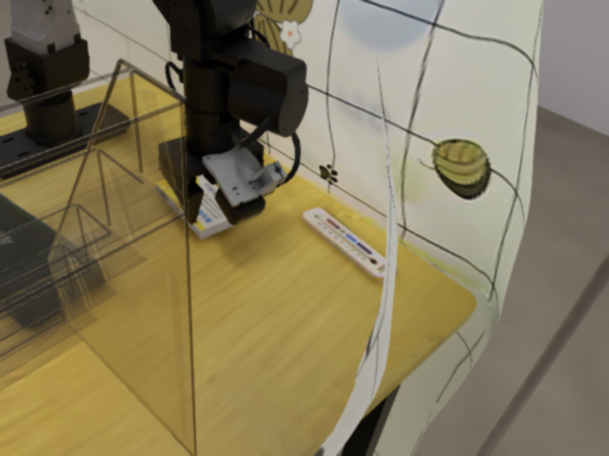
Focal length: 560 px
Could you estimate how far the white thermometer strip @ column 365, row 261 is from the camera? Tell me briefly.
Approximately 25.8 inches.
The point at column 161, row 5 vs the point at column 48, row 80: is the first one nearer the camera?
yep
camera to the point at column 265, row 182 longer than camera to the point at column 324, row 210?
nope
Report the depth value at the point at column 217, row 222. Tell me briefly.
Approximately 26.2 inches.
